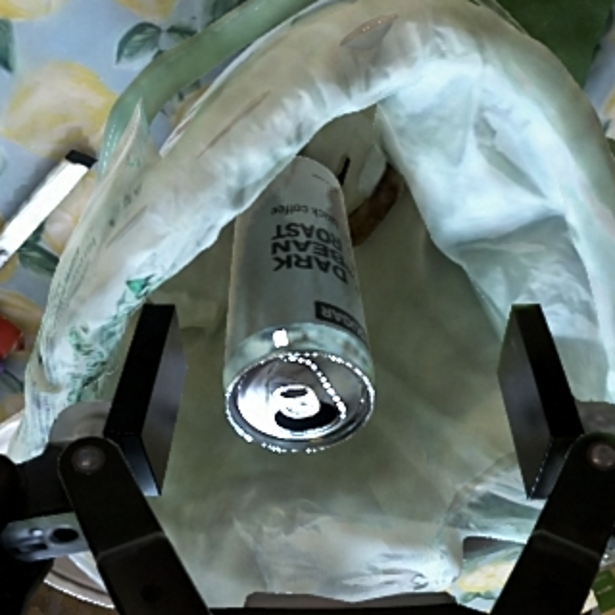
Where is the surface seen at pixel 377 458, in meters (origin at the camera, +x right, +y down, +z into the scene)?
(0.033, 0.073, 0.326)

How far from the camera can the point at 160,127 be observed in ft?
1.340

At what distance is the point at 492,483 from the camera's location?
27.4 cm

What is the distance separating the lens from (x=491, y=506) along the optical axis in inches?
10.90

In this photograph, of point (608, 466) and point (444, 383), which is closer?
point (608, 466)

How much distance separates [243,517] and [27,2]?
1.003 ft

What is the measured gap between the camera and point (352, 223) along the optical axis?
0.390 meters

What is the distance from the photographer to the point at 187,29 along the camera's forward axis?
36.9cm

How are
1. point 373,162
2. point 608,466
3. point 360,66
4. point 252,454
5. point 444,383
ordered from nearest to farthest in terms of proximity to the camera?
point 608,466, point 360,66, point 444,383, point 252,454, point 373,162

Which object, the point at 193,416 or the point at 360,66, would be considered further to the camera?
the point at 193,416

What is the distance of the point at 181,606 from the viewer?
90 mm

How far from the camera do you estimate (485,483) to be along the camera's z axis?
0.898 ft

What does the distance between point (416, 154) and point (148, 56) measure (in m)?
0.217

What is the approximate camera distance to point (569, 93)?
176mm

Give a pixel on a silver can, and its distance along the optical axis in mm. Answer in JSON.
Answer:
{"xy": [319, 350], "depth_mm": 235}

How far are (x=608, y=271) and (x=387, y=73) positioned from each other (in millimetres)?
91

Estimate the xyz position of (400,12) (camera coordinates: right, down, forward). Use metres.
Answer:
(0.026, -0.082, 0.179)

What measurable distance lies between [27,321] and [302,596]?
18.08 inches
